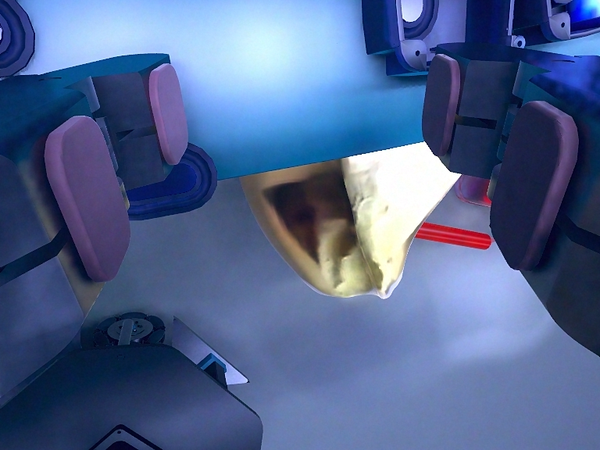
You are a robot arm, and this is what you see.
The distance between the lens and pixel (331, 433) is 1.26 meters.
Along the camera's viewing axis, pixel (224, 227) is 0.94 meters out.
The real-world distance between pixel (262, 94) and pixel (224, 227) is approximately 0.80 meters.
